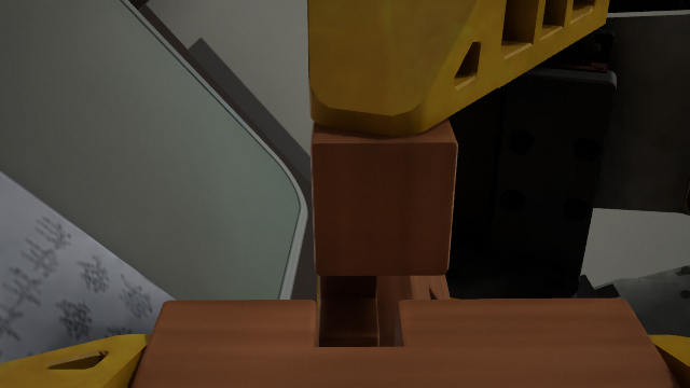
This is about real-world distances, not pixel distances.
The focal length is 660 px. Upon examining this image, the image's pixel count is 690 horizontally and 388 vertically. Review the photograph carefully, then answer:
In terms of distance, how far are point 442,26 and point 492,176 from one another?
0.090m

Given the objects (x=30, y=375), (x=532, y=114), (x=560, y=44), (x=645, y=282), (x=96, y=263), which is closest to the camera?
(x=30, y=375)

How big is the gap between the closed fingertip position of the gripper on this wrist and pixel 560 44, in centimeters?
5.9

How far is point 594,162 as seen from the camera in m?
0.155

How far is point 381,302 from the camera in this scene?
0.107 m

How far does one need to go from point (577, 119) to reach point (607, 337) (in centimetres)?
8.2

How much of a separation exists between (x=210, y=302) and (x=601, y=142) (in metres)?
0.104

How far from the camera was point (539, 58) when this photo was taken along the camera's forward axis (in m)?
0.105

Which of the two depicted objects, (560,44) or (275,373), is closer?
(275,373)

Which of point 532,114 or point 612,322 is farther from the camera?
point 532,114

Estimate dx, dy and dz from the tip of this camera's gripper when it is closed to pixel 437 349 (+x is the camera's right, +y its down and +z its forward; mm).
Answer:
(5, -5, -11)

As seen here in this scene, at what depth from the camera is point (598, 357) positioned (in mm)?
78

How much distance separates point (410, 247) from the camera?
9.0cm

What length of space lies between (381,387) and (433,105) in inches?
1.39

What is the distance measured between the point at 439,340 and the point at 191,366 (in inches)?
1.17

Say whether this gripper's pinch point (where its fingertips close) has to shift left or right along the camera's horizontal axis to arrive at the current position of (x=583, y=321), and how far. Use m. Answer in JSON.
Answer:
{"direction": "right", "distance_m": 0.024}

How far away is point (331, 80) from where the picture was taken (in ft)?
0.282

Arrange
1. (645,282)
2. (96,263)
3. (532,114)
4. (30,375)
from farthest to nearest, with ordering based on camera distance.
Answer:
(645,282) → (96,263) → (532,114) → (30,375)

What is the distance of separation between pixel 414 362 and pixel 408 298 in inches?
1.07

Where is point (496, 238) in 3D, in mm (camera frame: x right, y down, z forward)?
(40, 12, 173)

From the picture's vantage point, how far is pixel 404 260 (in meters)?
0.091

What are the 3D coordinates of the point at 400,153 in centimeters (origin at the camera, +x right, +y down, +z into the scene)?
(0.7, -0.5, 8.3)

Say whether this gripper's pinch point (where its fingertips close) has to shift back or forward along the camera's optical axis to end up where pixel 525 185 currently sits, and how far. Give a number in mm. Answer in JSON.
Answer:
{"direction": "forward", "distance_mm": 74}

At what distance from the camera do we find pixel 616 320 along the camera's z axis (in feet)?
0.275

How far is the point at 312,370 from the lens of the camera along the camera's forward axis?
0.076 meters

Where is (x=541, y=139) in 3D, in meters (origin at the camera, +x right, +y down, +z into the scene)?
(0.047, -0.013, 0.157)

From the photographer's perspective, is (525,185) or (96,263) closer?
(525,185)
